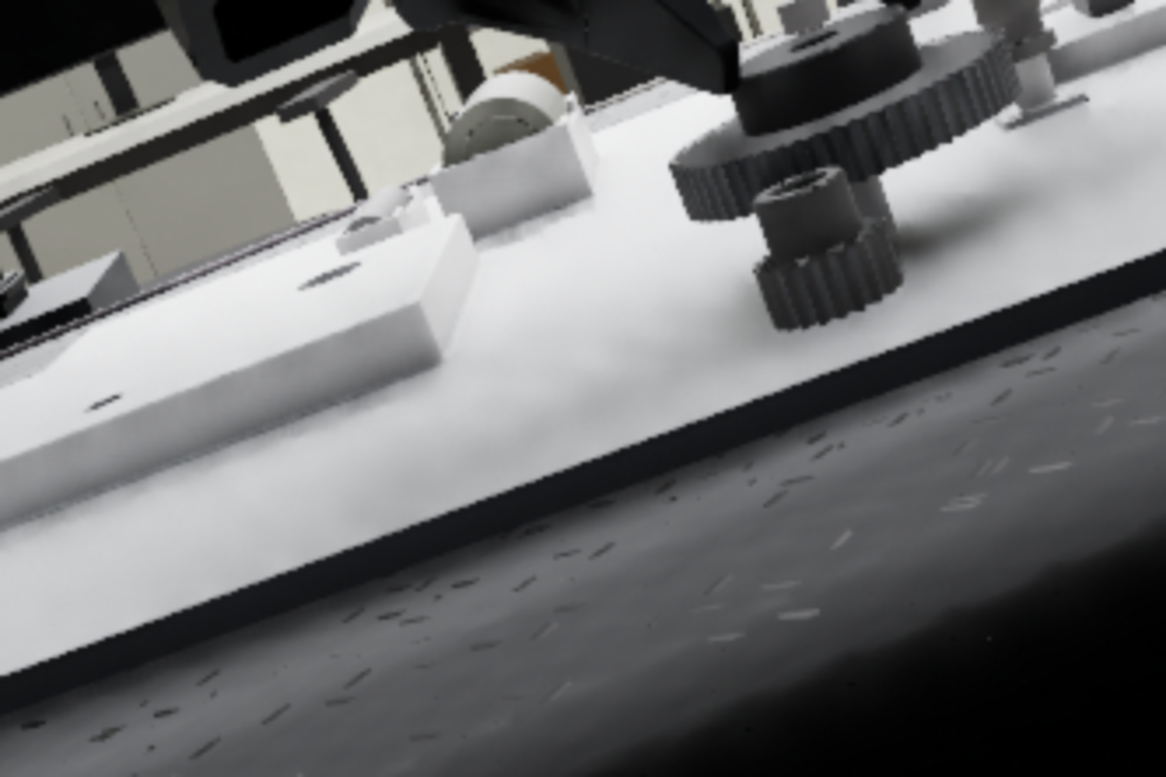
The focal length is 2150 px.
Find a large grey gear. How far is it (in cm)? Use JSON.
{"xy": [842, 85], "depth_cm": 36.2}
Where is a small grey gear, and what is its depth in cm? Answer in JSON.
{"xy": [803, 246], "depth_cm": 34.3}
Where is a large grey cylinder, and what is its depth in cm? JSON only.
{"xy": [495, 106], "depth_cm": 55.6}
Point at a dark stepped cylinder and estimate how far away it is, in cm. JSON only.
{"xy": [1027, 26], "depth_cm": 43.0}
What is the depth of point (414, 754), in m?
0.249
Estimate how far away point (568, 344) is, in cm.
40.4
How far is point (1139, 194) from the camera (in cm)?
34.6
